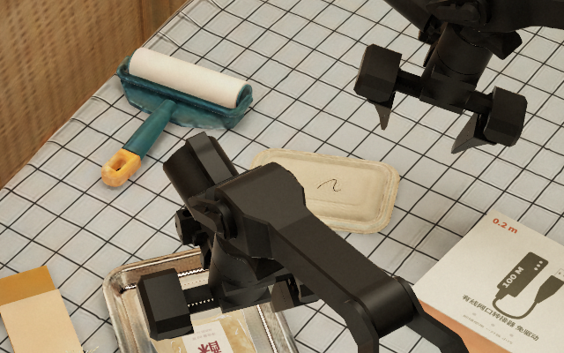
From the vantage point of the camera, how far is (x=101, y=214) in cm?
182.9

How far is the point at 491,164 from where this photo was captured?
1878mm

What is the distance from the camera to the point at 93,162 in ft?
6.224

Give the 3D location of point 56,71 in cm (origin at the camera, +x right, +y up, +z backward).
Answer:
(-35.6, 16.7, -242.6)

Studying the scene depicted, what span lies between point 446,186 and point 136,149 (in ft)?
1.250

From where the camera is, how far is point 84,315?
171.6 centimetres

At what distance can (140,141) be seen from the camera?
1.888 meters

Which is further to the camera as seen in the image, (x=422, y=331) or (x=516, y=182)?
(x=516, y=182)

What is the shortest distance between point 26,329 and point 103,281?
0.332ft

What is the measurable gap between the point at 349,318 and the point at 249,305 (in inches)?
10.85

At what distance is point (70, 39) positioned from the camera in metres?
2.435

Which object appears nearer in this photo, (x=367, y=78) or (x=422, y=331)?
(x=422, y=331)

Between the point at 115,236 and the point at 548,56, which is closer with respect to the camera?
the point at 115,236

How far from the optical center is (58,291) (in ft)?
5.693

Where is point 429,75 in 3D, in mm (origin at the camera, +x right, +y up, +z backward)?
(157, 107, -1628)

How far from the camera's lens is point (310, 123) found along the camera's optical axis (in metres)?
1.941

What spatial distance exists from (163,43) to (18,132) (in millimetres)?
426

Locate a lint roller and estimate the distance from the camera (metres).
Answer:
(212, 101), 1.939 metres
